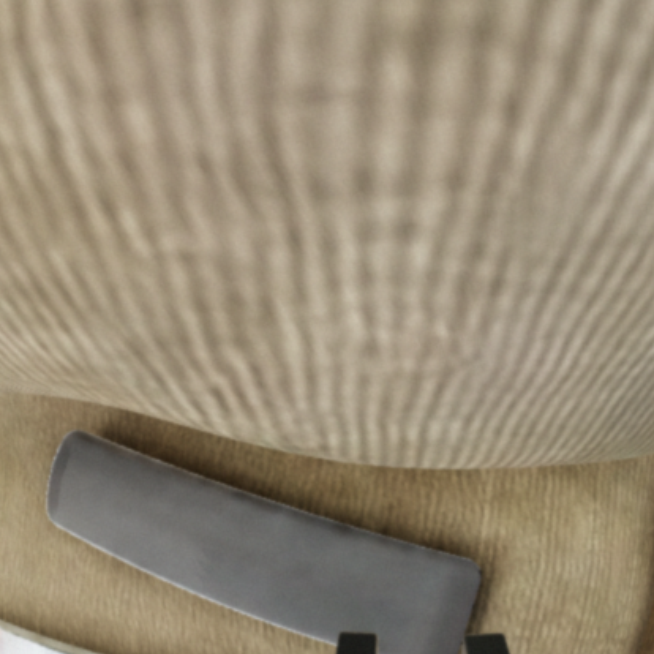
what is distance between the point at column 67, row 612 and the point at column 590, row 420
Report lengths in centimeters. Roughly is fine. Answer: 23 cm
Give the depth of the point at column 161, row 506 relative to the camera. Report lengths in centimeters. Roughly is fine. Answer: 16 cm
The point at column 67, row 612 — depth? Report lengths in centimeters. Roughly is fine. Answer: 17 cm
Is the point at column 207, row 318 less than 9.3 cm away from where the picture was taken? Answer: yes
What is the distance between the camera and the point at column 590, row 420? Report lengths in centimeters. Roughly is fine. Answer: 8 cm
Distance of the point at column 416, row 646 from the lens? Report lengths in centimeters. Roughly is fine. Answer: 13 cm
